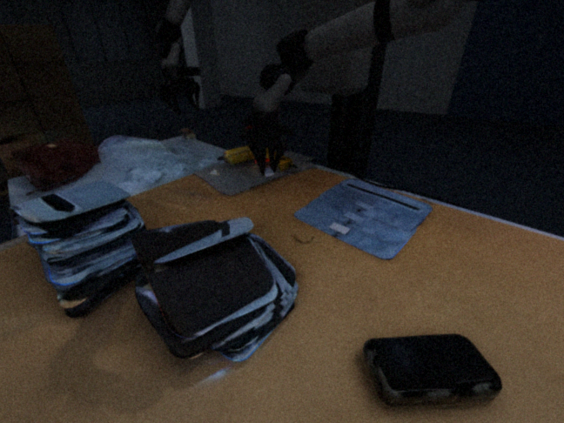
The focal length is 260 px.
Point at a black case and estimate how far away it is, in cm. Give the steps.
Location: (439, 359)
Opposite edges: (368, 374), (491, 367)
Apparent size = sqrt((491 - 368)^2 + (374 - 367)^2) = 123 px
Actual size ≈ 11.0 cm
Distance = focal length * actual size / apparent size = 260 * 11.0 / 123 = 23.3 cm
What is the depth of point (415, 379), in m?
0.23
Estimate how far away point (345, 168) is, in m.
0.84
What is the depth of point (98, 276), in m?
0.37
